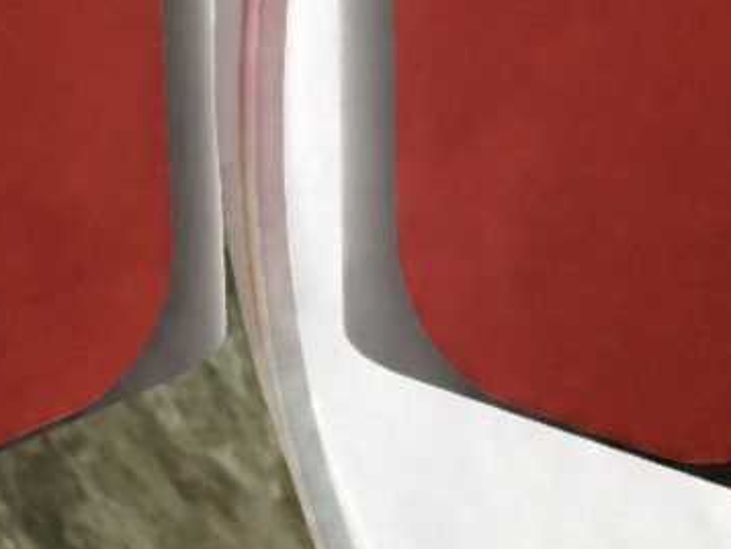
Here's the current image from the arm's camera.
Input: am i right that the surface at (x=383, y=212) is further from camera than the surface at (x=275, y=476)
(Y/N)
Output: N
Input: Is the surface at (x=56, y=511) less than 2 metres out from the lens? (Y/N)
Output: Y
Input: How far from the surface at (x=424, y=445) is the surface at (x=162, y=148) (metres)? Tell me briefly.
Output: 0.047 metres or so.
Input: At what distance from the camera does the surface at (x=62, y=433) appear (metres)? Tell me briefly.
Output: Estimated at 1.355 metres.
Input: Do you think the surface at (x=162, y=148) or the surface at (x=424, y=445) is closer to the camera? Tell me briefly.
Output: The surface at (x=162, y=148).
Input: Give the depth of the surface at (x=494, y=341) relative to the camera. Report lengths in metres. Tell me briefly.
Output: Close to 0.129 metres.
